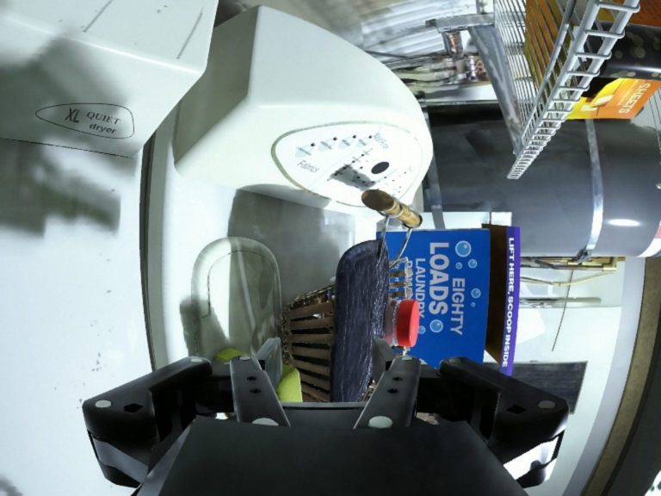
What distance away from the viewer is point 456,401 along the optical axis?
0.334ft

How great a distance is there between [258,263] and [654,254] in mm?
1256

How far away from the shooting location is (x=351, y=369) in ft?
0.858

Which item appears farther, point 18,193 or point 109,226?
point 109,226

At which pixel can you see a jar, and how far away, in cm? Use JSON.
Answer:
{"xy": [389, 315], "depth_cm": 38.2}

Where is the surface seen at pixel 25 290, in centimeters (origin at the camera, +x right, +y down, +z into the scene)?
(-17.8, 2.5, 11.6)

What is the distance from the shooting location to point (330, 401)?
238 millimetres

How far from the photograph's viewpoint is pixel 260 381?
0.084 metres

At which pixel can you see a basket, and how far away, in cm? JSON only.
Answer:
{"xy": [313, 306], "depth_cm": 28.8}

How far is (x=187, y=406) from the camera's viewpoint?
106 millimetres

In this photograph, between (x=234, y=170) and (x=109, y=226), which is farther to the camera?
(x=234, y=170)

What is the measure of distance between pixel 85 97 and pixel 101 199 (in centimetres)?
7.2

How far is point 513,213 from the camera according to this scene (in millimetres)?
786

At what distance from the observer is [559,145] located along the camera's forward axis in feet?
2.299

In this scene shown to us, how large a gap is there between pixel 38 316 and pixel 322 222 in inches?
14.02

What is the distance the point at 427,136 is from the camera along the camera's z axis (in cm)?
35.2

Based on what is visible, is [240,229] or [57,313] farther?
[240,229]

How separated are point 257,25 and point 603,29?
241 mm

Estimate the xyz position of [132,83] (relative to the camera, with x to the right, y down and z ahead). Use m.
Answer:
(-0.109, -0.091, 0.128)
